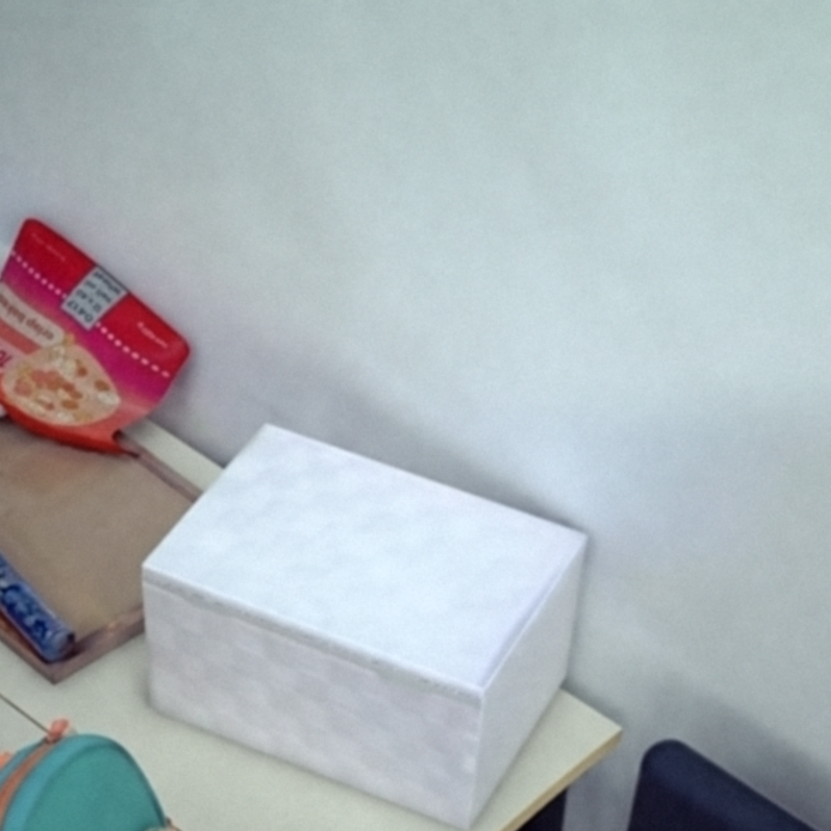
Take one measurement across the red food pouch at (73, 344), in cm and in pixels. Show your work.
Physical size ≈ 18.9 cm
Edge pixels: (25, 426), (113, 277)
Size in the image = √((113 - 25)² + (426 - 277)²) = 173 px
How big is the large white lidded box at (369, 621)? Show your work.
Physical size ≈ 40.4 cm
Edge pixels: (162, 541), (554, 693)
Size in the image = √((554 - 162)² + (693 - 541)²) = 420 px
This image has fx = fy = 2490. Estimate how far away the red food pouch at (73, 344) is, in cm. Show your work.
Depth = focal length × physical size / size in the image = 2490 × 18.9 / 173 = 272.0 cm
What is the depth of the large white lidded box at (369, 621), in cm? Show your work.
Depth = focal length × physical size / size in the image = 2490 × 40.4 / 420 = 239.5 cm
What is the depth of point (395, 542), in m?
2.312
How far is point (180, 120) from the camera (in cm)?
246.6
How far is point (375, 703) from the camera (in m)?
2.246
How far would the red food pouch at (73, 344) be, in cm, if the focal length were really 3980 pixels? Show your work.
Depth = focal length × physical size / size in the image = 3980 × 18.9 / 173 = 434.8 cm
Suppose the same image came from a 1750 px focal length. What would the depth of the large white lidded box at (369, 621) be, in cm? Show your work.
Depth = focal length × physical size / size in the image = 1750 × 40.4 / 420 = 168.3 cm
